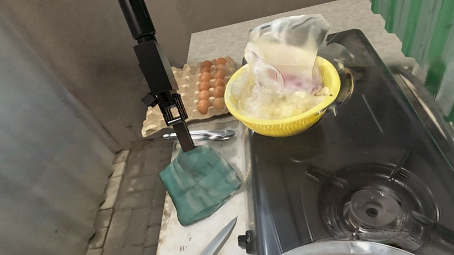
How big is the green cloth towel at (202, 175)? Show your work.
True size ~ 16.1 cm
Endpoints: (172, 202), (223, 158)
Size in pixels = sqrt((223 - 172)**2 + (202 - 158)**2) = 67 px
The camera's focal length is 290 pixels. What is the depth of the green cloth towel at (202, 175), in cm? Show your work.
Distance from the camera = focal length * true size / size in pixels = 290 * 16.1 / 67 = 69.7 cm
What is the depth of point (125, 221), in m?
1.465
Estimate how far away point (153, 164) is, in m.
1.691
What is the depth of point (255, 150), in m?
0.579
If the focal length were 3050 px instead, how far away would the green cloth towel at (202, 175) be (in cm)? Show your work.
Distance from the camera = focal length * true size / size in pixels = 3050 * 16.1 / 67 = 732.9 cm
